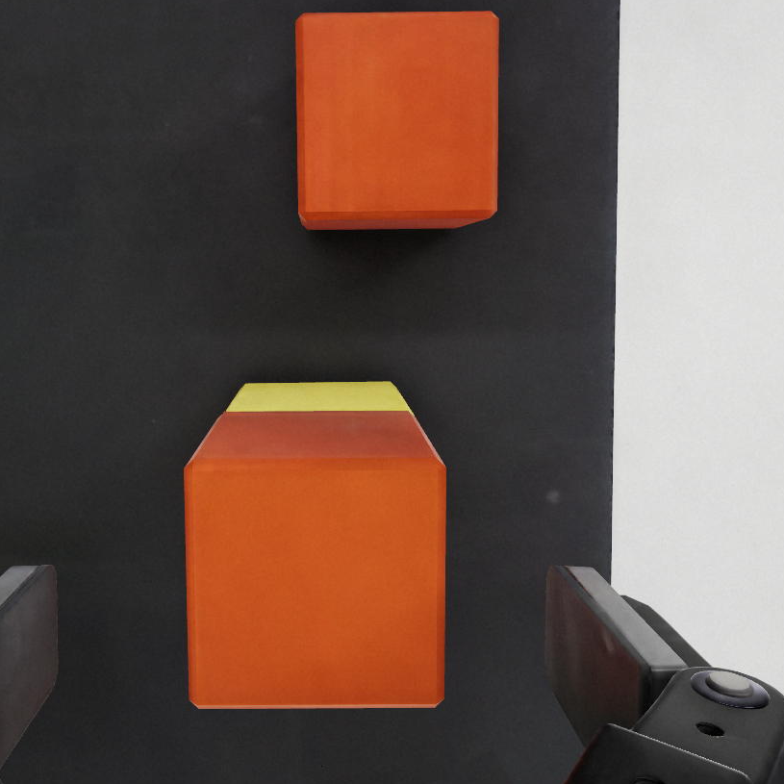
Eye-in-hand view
end effector tip to the surface at (178, 632) distance (inches):
4.9
fingertips to the surface at (540, 474) along approach axis (inches):
3.9
Cam-frame end effector up/down to face the surface at (675, 274):
up
left or right from the jaws to the surface at (675, 274):
right
L/R of the surface at (540, 474) w.r.t. gripper:
right
